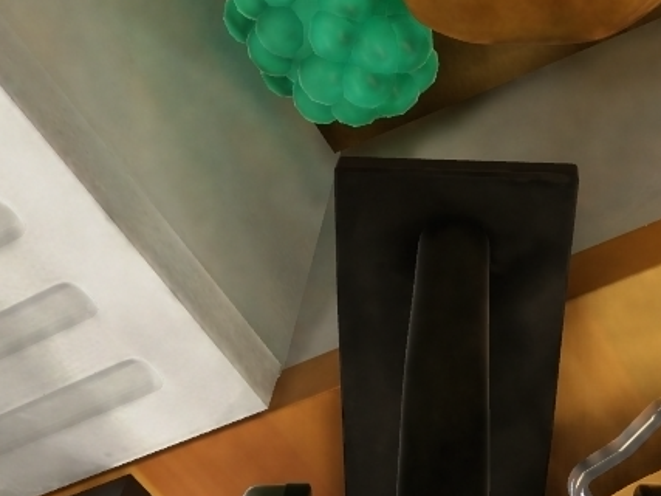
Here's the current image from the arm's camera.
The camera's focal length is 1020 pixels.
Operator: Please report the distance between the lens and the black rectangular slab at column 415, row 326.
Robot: about 12.9cm
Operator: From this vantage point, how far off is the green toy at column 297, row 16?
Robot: about 21.4cm
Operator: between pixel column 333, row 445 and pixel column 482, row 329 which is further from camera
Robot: pixel column 333, row 445
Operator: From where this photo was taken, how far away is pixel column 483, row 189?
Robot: about 14.2cm
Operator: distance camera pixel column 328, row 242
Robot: about 22.5cm
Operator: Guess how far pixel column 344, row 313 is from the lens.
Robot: about 15.8cm
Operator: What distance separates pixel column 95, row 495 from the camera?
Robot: about 19.8cm
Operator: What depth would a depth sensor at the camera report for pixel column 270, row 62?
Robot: about 22.1cm
